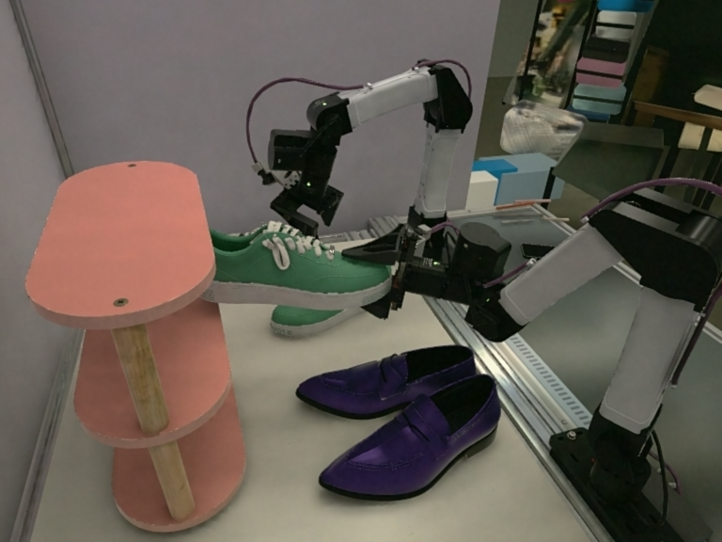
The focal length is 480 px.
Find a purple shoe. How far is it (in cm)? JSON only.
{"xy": [446, 413], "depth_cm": 77.5}
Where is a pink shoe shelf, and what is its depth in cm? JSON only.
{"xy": [110, 267], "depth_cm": 49.7}
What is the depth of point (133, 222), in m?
0.58
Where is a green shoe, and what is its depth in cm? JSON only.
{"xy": [229, 287], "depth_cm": 67.7}
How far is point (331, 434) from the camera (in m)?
0.77
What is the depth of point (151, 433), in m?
0.53
